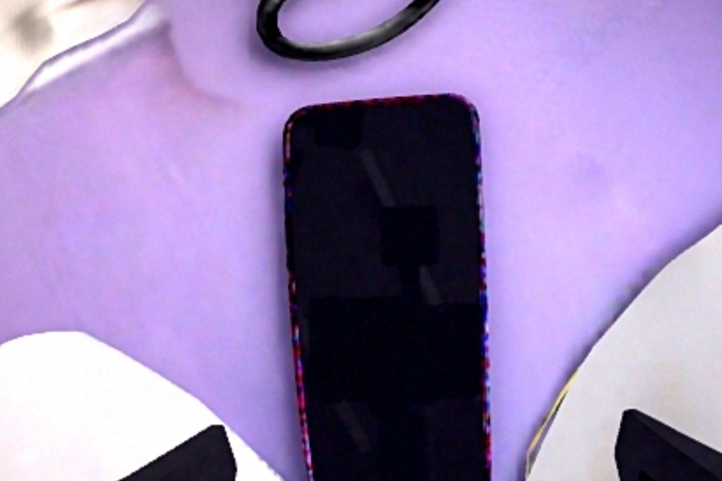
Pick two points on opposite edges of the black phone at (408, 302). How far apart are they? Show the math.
Actual size ≈ 7.2 cm
Edges: (290, 308), (487, 299)
Size in pixels = sqrt((487 - 290)^2 + (308 - 299)^2) = 197 px
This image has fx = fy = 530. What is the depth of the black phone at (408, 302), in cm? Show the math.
Distance from the camera = focal length * actual size / size in pixels = 530 * 7.2 / 197 = 19.4 cm
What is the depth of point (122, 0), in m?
0.183
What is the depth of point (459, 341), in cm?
19.3
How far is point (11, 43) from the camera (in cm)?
18.1
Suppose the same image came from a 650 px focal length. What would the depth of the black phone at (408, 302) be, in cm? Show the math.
Distance from the camera = focal length * actual size / size in pixels = 650 * 7.2 / 197 = 23.8 cm
